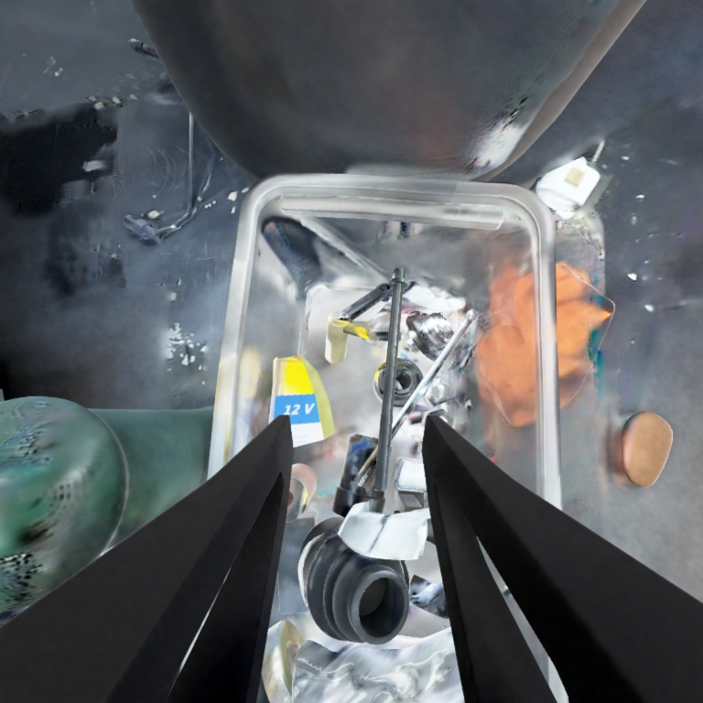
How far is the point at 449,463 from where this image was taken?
0.229ft

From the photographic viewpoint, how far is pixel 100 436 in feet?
0.394

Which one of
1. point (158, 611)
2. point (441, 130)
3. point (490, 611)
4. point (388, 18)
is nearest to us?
point (158, 611)

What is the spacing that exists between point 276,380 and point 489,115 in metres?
0.202

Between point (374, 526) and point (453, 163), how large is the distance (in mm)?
246

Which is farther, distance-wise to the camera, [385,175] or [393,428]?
[393,428]

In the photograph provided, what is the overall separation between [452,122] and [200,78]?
14.9 centimetres

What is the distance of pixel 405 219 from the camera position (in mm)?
220

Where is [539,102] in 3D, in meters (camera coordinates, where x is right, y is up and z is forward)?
(0.111, 0.147, 0.195)

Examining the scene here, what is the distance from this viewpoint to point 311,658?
0.218m

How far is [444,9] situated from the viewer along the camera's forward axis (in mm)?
129

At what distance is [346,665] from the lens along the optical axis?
0.215m

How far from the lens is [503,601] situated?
6.8 centimetres

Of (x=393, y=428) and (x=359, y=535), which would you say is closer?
(x=359, y=535)

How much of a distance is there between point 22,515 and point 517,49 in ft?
0.854

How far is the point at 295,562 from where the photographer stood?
0.878 feet

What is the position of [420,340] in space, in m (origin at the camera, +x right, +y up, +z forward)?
(0.058, 0.009, 0.280)
